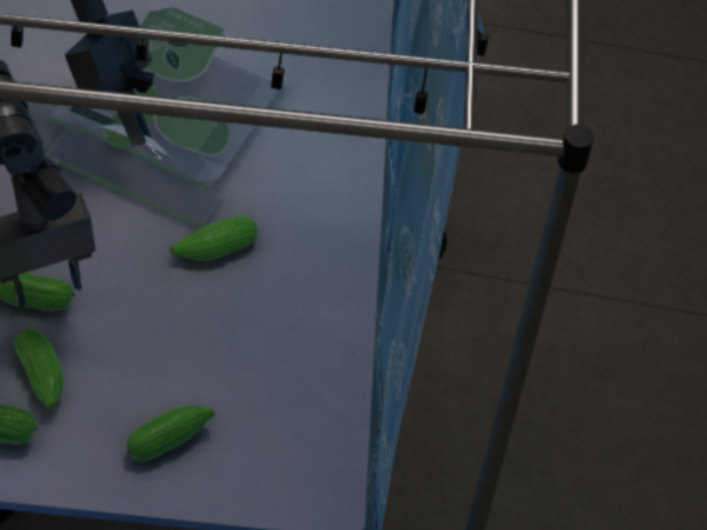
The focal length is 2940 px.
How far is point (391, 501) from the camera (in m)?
4.911
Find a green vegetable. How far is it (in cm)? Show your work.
Pixel: (224, 243)
Edge pixels: (178, 255), (256, 224)
Span in the image = sqrt((256 - 178)**2 + (255 - 224)**2) = 84 px
Actual span ~ 12.6 cm
Depth = focal length * actual span / span in the image = 2940 * 12.6 / 84 = 441.0 cm
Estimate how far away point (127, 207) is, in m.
4.316
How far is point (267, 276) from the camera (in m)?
4.253
